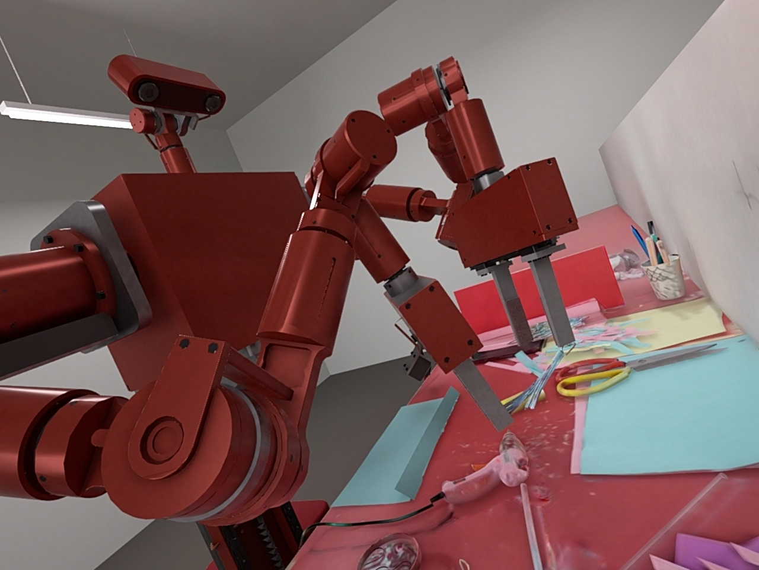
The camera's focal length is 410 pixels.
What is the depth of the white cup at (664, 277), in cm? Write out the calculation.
Actual size ≈ 8.0 cm
Edges: (661, 264), (670, 299)
Size in the image = √((670 - 661)² + (299 - 264)²) = 36 px
Distance from the camera = focal length × actual size / size in the image = 410 × 8.0 / 36 = 91.1 cm
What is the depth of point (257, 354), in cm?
54.1
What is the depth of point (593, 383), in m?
0.648
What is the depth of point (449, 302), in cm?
35.6
